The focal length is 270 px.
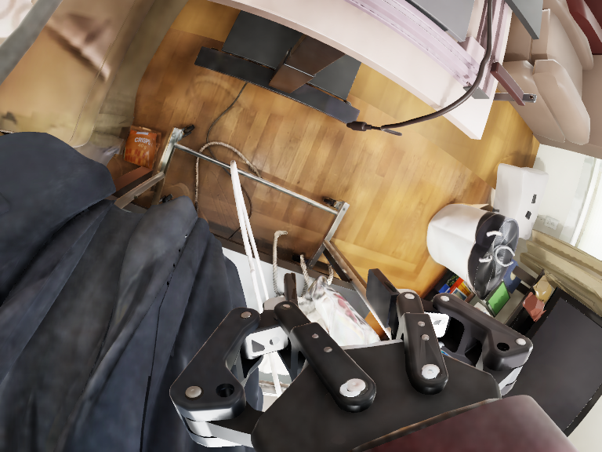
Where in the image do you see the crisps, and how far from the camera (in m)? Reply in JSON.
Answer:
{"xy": [145, 142], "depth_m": 0.862}

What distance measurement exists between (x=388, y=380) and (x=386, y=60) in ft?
1.246

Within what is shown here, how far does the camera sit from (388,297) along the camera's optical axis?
0.133 m

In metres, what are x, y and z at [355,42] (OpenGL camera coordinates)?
(0.073, 0.245, -0.293)

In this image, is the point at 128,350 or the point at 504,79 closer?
the point at 128,350

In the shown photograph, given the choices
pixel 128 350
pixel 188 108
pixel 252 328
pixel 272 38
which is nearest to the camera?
pixel 252 328

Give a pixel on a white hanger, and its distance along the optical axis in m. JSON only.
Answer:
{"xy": [241, 217], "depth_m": 0.289}

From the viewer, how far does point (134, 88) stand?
0.761 metres

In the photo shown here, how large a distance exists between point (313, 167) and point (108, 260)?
901 millimetres

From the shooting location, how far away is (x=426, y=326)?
9.1 cm

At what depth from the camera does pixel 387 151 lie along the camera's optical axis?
113.6cm

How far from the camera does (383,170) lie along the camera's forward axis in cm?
116.6

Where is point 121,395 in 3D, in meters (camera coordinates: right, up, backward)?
(-0.135, -0.126, -0.138)

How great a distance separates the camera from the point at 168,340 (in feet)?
0.725

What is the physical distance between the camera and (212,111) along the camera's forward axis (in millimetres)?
914

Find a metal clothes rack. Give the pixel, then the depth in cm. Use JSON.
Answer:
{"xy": [340, 212], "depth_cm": 105.8}

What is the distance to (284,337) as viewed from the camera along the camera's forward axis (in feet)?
0.374

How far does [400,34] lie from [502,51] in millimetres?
271

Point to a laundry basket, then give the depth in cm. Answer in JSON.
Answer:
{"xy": [491, 249], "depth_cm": 98.3}

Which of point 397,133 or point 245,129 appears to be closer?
point 397,133

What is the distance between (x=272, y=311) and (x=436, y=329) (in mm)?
84
